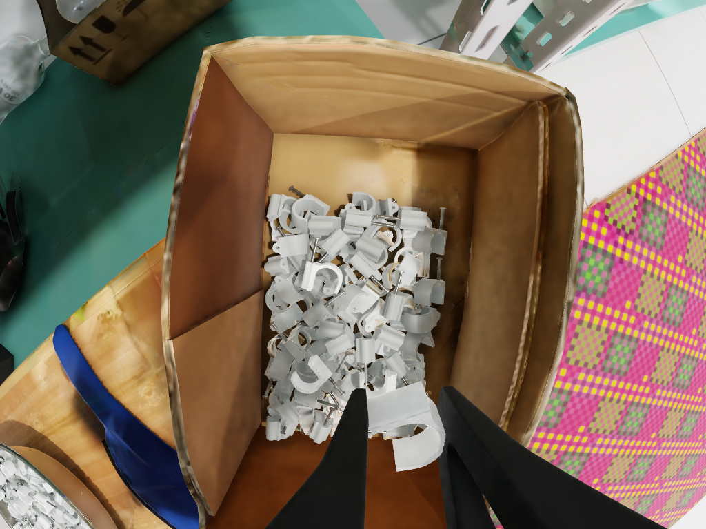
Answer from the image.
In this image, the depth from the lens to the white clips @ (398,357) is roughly 22 cm.
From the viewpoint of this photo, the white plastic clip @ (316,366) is 21 cm away.
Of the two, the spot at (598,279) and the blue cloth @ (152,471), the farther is the spot at (598,279).
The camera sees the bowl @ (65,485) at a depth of 23 cm.
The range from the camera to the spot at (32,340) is 38 cm.
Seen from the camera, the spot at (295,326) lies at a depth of 24 cm.
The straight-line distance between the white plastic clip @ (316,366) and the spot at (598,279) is 58 cm.
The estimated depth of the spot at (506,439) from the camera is 6 cm.
